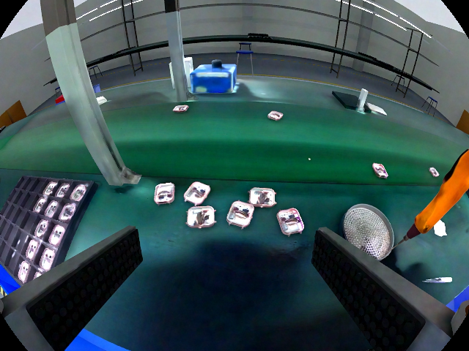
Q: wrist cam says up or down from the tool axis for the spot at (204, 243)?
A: Down
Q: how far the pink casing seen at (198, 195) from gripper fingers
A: 9.6 inches
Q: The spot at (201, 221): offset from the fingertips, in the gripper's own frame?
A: 1.9 inches left / 2.1 inches down / 7.5 inches forward
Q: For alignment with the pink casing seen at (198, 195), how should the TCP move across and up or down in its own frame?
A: 2.4 inches left / 0.7 inches down
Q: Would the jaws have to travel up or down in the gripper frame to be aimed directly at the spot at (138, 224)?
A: Down
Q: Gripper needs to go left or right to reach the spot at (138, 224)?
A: Left
